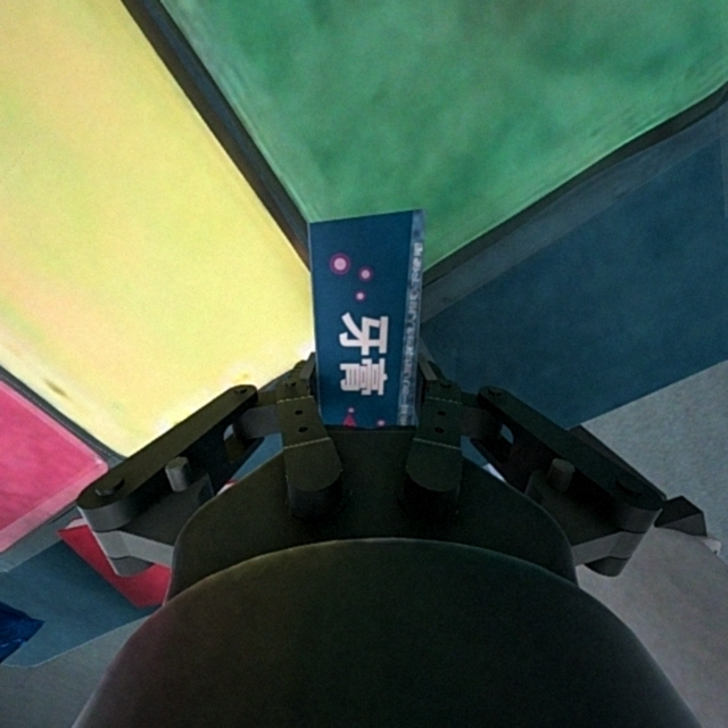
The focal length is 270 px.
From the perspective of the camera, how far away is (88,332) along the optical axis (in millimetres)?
223

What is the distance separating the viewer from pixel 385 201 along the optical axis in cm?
18.5

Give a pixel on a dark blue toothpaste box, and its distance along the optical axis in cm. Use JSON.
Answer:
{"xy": [353, 377], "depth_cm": 12.9}

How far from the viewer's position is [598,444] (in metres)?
0.384

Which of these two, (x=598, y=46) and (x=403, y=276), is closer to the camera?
(x=403, y=276)

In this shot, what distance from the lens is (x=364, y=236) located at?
105 millimetres

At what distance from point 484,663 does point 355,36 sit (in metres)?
0.245

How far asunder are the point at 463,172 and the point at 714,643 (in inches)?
16.75

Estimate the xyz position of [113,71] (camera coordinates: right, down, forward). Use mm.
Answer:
(-148, -173, 159)

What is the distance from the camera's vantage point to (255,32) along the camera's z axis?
0.499 ft

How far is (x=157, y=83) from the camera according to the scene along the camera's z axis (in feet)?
0.527

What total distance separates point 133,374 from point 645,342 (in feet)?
1.460

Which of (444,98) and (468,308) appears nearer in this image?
(444,98)

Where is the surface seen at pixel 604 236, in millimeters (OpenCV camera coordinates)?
(176, -93, 196)

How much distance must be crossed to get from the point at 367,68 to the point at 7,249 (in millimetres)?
282

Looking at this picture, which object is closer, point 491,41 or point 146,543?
point 146,543

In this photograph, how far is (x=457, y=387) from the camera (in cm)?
11.1

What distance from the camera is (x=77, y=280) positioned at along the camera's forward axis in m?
0.206
